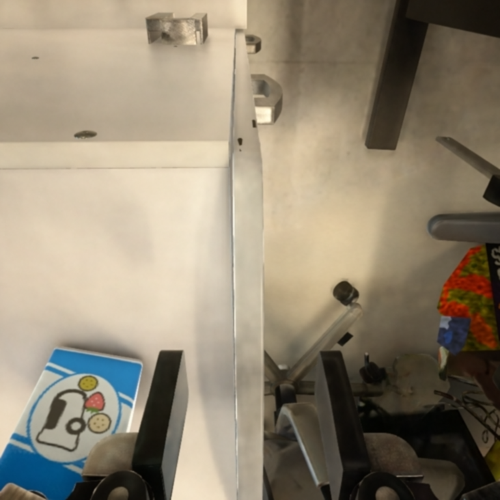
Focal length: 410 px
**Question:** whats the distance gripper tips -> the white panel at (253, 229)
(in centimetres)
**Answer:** It measures 4.2 cm.

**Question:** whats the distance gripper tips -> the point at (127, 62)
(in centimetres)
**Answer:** It measures 21.2 cm.

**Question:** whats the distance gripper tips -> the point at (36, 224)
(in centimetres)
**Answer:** It measures 9.0 cm.

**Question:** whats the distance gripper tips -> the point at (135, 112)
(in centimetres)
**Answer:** It measures 10.3 cm.

